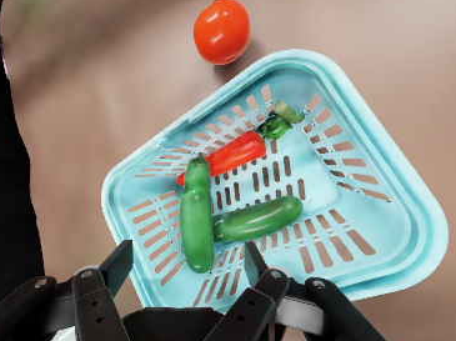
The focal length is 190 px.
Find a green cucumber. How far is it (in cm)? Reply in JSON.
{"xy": [198, 190], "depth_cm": 27.0}
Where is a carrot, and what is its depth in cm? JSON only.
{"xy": [251, 146], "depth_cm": 25.9}
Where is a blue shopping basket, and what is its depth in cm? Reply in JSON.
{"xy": [414, 244], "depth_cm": 12.7}
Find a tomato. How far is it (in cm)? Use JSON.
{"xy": [220, 21], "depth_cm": 22.9}
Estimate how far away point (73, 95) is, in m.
0.456
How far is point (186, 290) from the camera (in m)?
0.239
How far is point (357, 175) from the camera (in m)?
0.257
